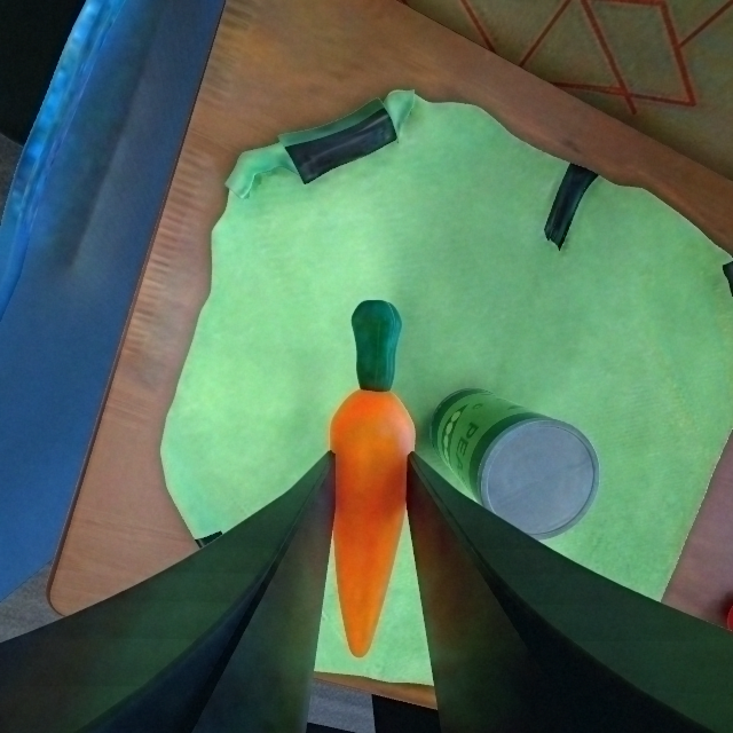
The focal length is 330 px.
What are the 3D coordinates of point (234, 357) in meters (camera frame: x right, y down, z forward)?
(-0.064, -0.004, 0.158)

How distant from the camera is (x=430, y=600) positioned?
0.245 ft

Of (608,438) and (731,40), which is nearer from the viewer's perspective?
(731,40)

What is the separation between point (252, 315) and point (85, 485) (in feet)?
0.383

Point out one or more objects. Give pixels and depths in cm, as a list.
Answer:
- carrot [377,458]: 9.8 cm
- green can [494,433]: 11.6 cm

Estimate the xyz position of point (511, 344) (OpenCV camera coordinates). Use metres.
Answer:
(0.076, -0.012, 0.170)

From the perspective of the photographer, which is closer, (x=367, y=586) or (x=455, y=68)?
(x=367, y=586)

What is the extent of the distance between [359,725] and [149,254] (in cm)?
142.7

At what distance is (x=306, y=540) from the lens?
0.061 meters

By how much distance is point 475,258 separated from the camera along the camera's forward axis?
0.536ft

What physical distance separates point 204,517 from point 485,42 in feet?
0.878

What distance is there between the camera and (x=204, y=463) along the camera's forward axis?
0.531 ft

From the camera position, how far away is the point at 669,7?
12.4cm

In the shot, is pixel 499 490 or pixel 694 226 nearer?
pixel 499 490

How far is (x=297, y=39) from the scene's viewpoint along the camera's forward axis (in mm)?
146

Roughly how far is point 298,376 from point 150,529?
0.355ft

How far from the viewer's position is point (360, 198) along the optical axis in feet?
0.508

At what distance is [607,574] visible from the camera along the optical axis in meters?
0.192
